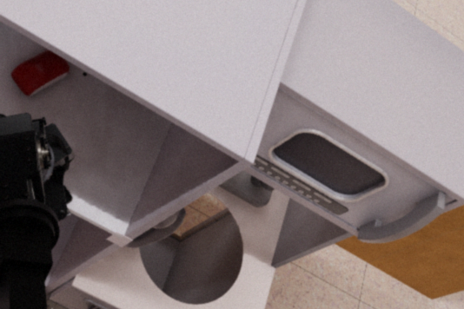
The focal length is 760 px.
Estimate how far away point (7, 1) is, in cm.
54.2
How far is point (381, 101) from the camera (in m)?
0.755
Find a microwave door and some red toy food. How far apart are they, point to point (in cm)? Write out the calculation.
Microwave door: pixel (388, 188), depth ≈ 78.3 cm
Red toy food: pixel (49, 62), depth ≈ 77.1 cm
Gap in the image plane ≈ 36.9 cm
Depth gap = 78.3 − 77.1 = 1.2 cm
Total distance = √(gap in the image plane² + depth gap²) = √(36.9² + 1.2²) = 36.9 cm
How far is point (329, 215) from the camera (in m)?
0.852
